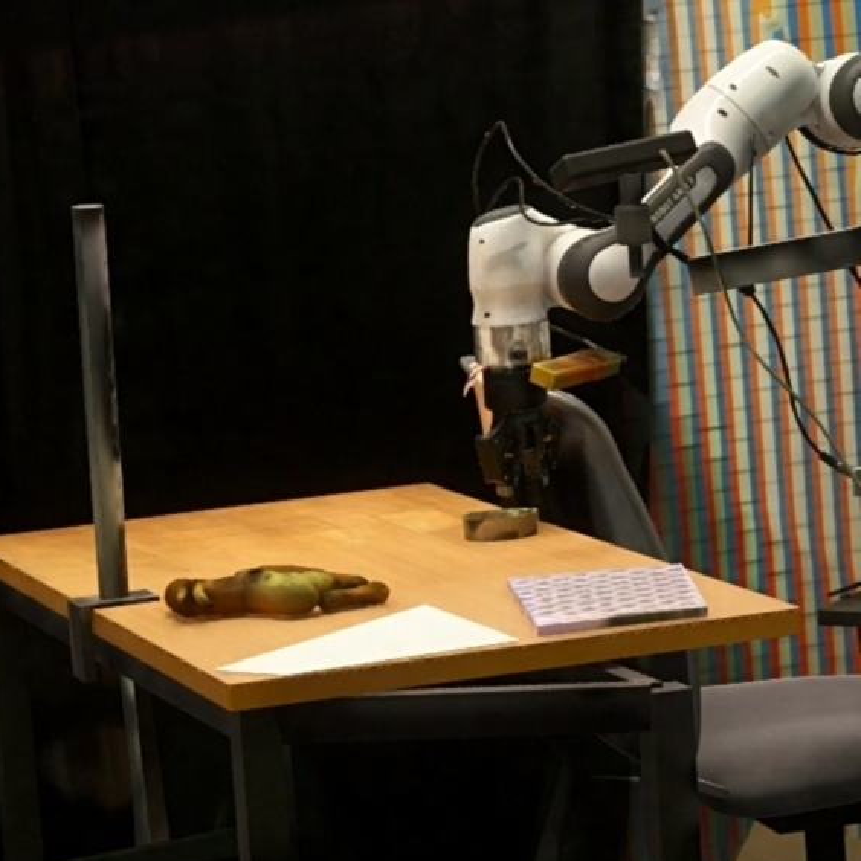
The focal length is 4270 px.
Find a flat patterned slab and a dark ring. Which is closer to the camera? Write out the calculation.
Flat patterned slab: at (658, 597), depth ≈ 438.0 cm
Dark ring: at (515, 528), depth ≈ 491.6 cm
Compare the depths: 438.0 < 491.6
Closer to the camera: flat patterned slab
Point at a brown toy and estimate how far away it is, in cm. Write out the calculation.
Pixel: (284, 594)
Edge pixels: (165, 593), (387, 587)
Size in the image = √((387 - 165)² + (593 - 587)²) = 222 px
Physical size ≈ 24.2 cm
Distance = focal length · physical size / size in the image = 4270 · 24.2 / 222 = 465.5 cm
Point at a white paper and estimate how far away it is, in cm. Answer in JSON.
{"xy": [342, 648], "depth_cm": 429.3}
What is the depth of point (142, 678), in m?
4.572
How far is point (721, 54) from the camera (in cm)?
580.6
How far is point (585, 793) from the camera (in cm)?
585.5
